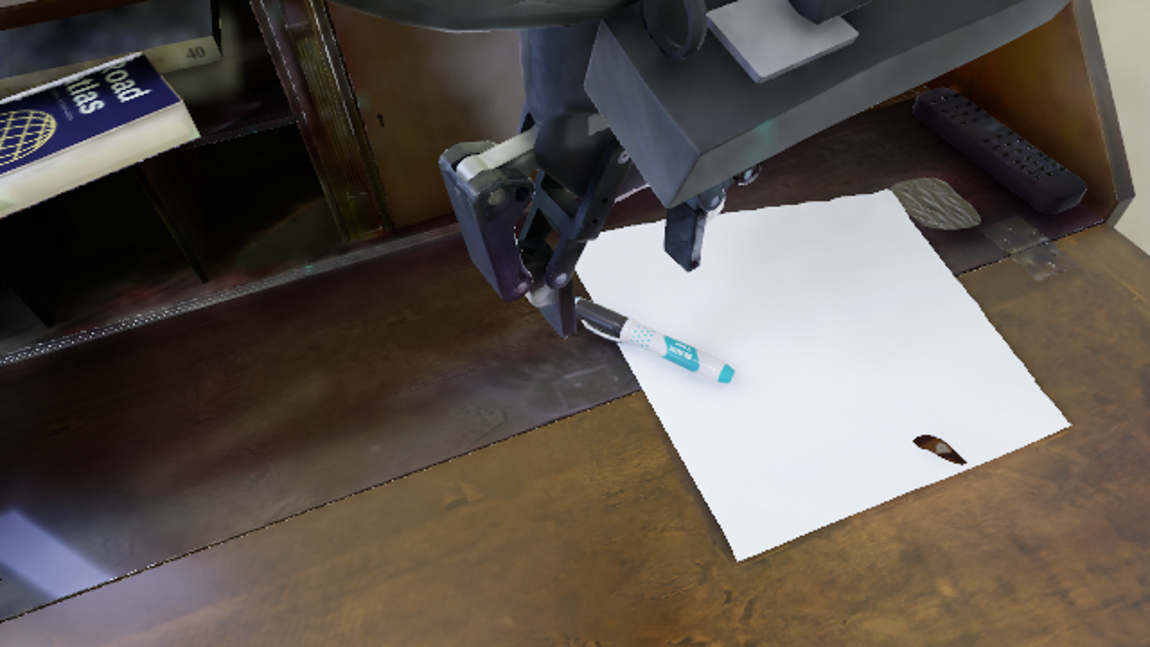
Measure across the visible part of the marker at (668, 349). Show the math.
Actual size ≈ 8.7 cm
Edge pixels: (623, 328), (732, 378)
Size in pixels = √((732 − 623)² + (378 − 328)²) = 120 px
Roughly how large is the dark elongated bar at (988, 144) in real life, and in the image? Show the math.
Actual size ≈ 17.9 cm
Edge pixels: (919, 95), (1074, 205)
Size in pixels = √((1074 − 919)² + (205 − 95)²) = 190 px
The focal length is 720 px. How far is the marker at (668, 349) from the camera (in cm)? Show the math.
Depth = focal length × actual size / size in pixels = 720 × 8.7 / 120 = 52.2 cm
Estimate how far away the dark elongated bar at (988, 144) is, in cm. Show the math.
Depth = focal length × actual size / size in pixels = 720 × 17.9 / 190 = 67.8 cm
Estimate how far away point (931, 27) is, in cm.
15.6
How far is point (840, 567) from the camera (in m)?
0.436
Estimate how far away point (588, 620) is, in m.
0.421
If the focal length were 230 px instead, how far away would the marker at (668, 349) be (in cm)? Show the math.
Depth = focal length × actual size / size in pixels = 230 × 8.7 / 120 = 16.7 cm
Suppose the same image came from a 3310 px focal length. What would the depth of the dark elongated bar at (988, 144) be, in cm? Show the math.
Depth = focal length × actual size / size in pixels = 3310 × 17.9 / 190 = 311.8 cm
